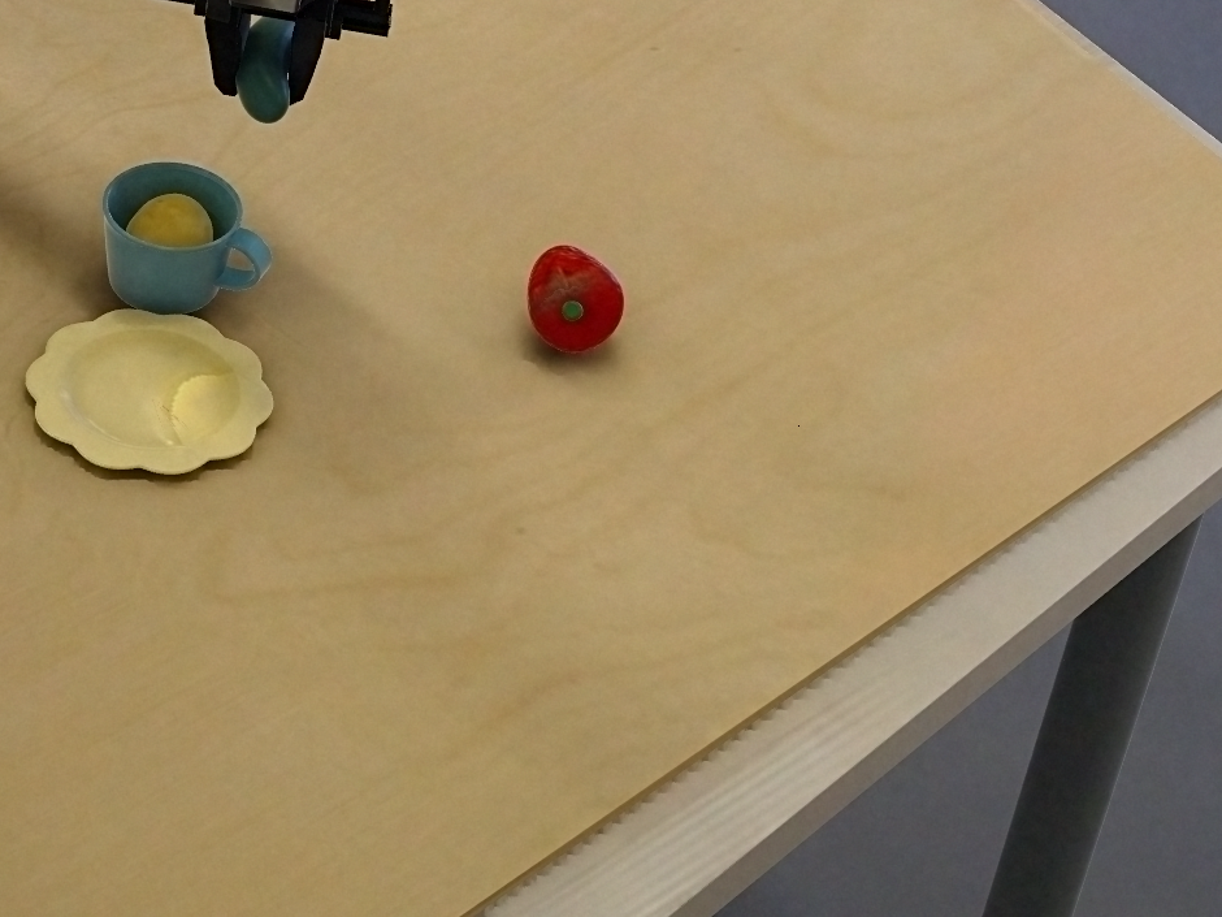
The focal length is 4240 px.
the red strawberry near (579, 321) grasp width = 0.04 m
